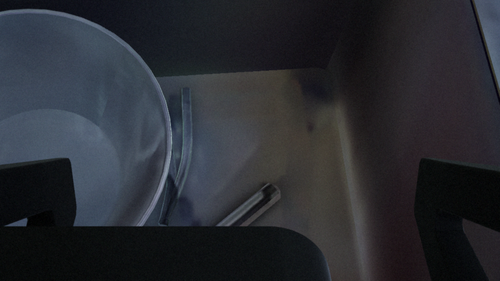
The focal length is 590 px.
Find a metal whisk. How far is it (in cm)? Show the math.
Position in the image: (256, 210)
Edge pixels: (243, 202), (256, 218)
Apparent size = √((256 - 243)² + (218 - 202)²) = 21 px
Actual size ≈ 2.0 cm
Depth = focal length × actual size / apparent size = 590 × 2.0 / 21 = 56.2 cm
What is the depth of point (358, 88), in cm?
57.0
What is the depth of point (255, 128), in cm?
63.0
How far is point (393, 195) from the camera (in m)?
0.496
